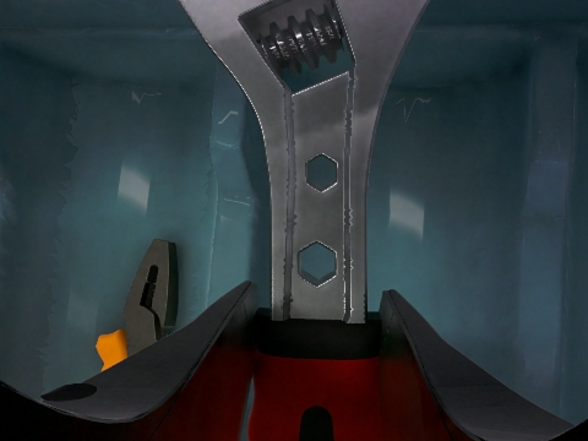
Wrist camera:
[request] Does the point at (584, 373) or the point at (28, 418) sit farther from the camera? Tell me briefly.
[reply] The point at (584, 373) is deeper.
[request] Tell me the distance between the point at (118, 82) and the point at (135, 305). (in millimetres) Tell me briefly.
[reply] approx 115 mm
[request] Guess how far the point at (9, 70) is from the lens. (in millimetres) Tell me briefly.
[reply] Looks like 285 mm.
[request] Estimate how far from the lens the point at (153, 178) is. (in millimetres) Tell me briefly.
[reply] Its depth is about 313 mm.
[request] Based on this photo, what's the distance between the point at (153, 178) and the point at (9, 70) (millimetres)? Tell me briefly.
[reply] It's about 82 mm.
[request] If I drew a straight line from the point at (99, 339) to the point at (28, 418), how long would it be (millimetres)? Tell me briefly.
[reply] approx 263 mm
